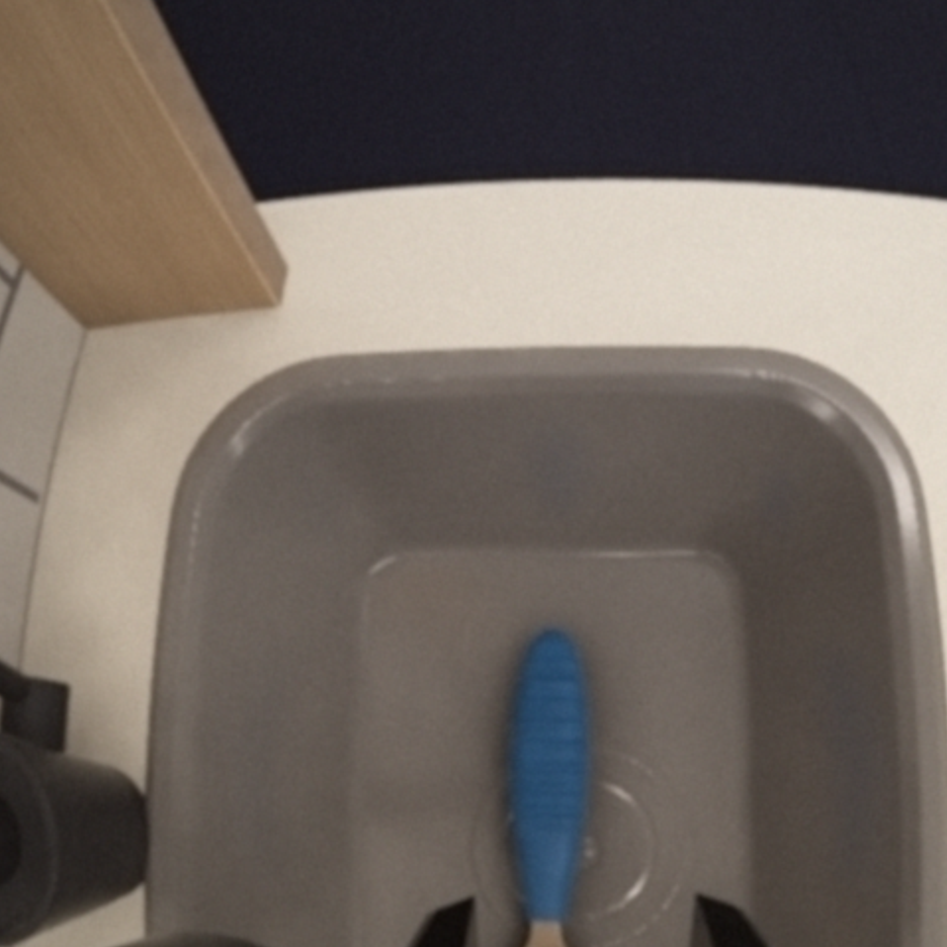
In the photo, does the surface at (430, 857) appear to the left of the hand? Yes.
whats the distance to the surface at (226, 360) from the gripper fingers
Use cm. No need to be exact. The distance from the fingertips to the surface at (226, 360) is 17 centimetres.
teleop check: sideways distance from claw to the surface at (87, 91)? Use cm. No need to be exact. For the fingers to line up with the surface at (87, 91), the hand should shift 10 centimetres to the left.
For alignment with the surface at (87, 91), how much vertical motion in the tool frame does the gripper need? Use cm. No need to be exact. In the eye-in-hand camera, the up/down gap between the gripper's aim and the surface at (87, 91) is 17 centimetres up.
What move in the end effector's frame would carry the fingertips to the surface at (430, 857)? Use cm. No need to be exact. The fingertips will meet the surface at (430, 857) after a gripper-frame move of 4 centimetres to the left, 3 centimetres down and 7 centimetres forward.
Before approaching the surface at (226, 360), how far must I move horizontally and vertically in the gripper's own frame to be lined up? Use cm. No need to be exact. The alignment correction needed for the surface at (226, 360) in gripper coordinates is 10 centimetres to the left and 12 centimetres up.
